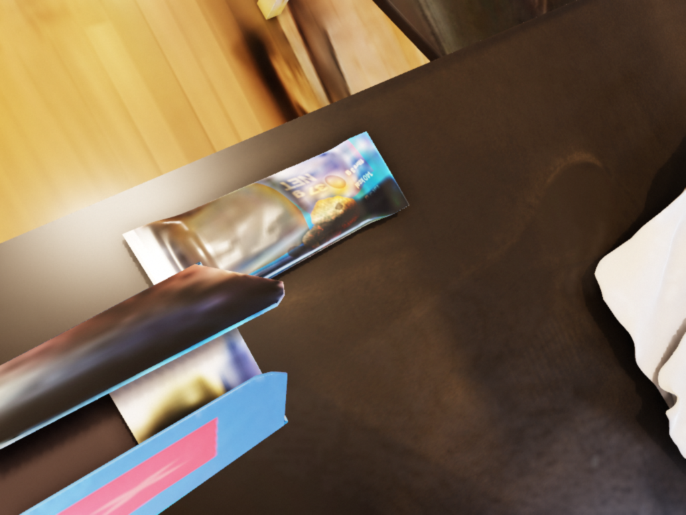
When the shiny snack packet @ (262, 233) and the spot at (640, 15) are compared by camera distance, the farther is the spot at (640, 15).
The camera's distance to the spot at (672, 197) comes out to 15.7 inches.
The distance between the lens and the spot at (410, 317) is 11.5 inches.
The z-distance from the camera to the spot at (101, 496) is 3.1 inches.
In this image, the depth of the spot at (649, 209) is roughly 15.2 inches.
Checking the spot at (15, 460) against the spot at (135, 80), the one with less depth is the spot at (15, 460).
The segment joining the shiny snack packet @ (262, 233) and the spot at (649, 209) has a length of 11.9 inches.
